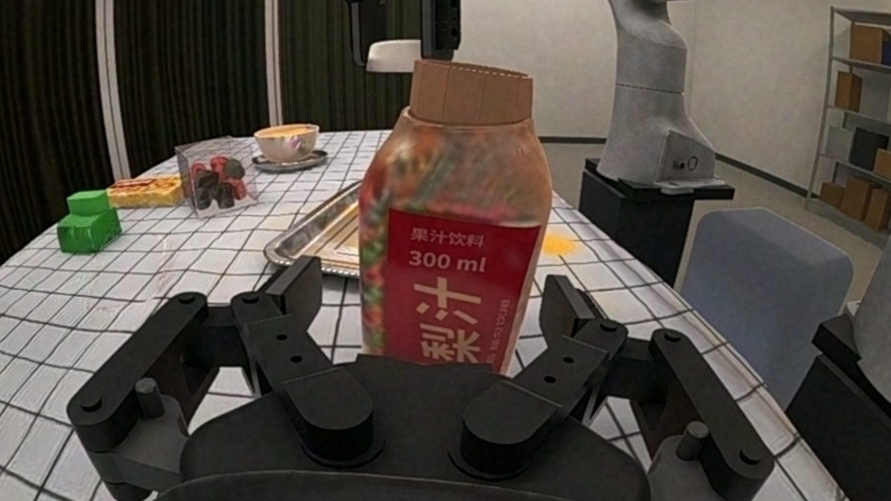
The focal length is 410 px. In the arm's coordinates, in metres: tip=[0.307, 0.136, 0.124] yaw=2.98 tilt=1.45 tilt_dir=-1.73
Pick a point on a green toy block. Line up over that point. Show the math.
Green toy block: pixel (94, 223)
Where the gripper would land: (433, 414)
Gap right in the image ~ -0.388 m
Gap up in the image ~ 0.173 m
Image right, in the arm's axes = (cos(yaw), sin(yaw)) = (cos(2.98), sin(2.98)) = (-0.987, 0.161)
Image up, in the arm's axes = (-sin(yaw), cos(yaw)) = (-0.161, -0.987)
Move = gap right * image right + gap up * image up = -0.388 * (-0.987, 0.161) + 0.173 * (-0.161, -0.987) = (0.355, -0.233) m
Target = tip + move = (0.307, 0.136) + (0.355, -0.233) = (0.662, -0.097) m
Length of the move = sqrt(0.355**2 + (-0.233)**2) = 0.425 m
Lined up before moving (within 0.02 m)? 0.425 >= 0.02, so no
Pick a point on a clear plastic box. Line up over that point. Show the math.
Clear plastic box: pixel (221, 186)
Where the gripper would land: (433, 414)
Gap right in the image ~ -0.273 m
Gap up in the image ~ 0.294 m
Image right, in the arm's axes = (cos(yaw), sin(yaw)) = (cos(2.98), sin(2.98)) = (-0.987, 0.161)
Image up, in the arm's axes = (-sin(yaw), cos(yaw)) = (-0.161, -0.987)
Move = gap right * image right + gap up * image up = -0.273 * (-0.987, 0.161) + 0.294 * (-0.161, -0.987) = (0.222, -0.334) m
Target = tip + move = (0.307, 0.136) + (0.222, -0.334) = (0.529, -0.198) m
Length of the move = sqrt(0.222**2 + (-0.334)**2) = 0.401 m
Lined up before moving (within 0.02 m)? 0.401 >= 0.02, so no
